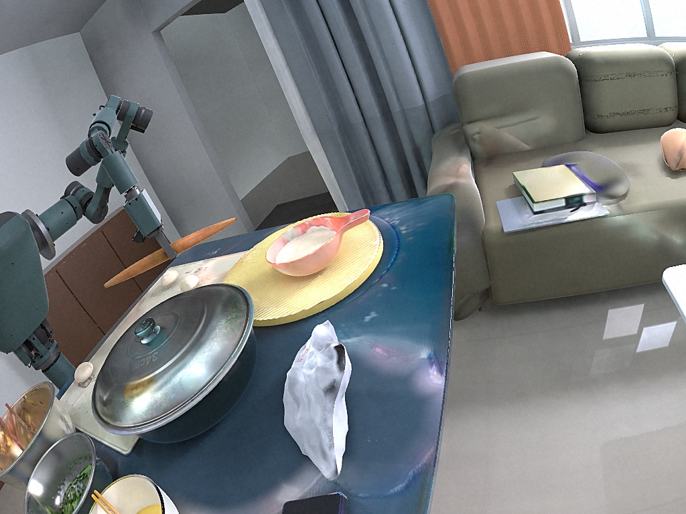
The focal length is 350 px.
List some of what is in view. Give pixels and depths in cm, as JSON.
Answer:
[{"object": "brown wooden rolling pin", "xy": [155, 259], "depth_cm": 67.5}, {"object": "large lidded pot", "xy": [206, 411], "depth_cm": 42.7}, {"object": "steel pot lid", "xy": [158, 357], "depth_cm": 44.3}, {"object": "white plastic bag", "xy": [306, 411], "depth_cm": 38.4}, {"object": "pink flour bowl", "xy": [313, 245], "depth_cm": 73.0}]

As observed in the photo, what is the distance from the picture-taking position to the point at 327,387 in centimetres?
37.8

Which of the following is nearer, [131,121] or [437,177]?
[131,121]

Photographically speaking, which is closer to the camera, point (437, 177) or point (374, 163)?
point (437, 177)

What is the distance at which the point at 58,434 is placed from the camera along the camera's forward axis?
18.13 inches

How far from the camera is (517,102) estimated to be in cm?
150.4

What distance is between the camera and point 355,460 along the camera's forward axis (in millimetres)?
362

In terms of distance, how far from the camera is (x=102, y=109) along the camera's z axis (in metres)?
0.67

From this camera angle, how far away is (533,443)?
3.012 ft

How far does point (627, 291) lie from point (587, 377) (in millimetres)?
514

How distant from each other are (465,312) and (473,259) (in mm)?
269

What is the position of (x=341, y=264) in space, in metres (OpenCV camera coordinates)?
(-0.003, 0.014, 0.705)

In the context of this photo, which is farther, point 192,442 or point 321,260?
point 321,260

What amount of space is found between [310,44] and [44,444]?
7.629 feet

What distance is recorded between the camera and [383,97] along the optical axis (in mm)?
2100

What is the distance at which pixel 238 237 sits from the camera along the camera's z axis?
1117 mm

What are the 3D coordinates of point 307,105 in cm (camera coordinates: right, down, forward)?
(-23.3, -100.3, 216.7)

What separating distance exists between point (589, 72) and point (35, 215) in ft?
7.69
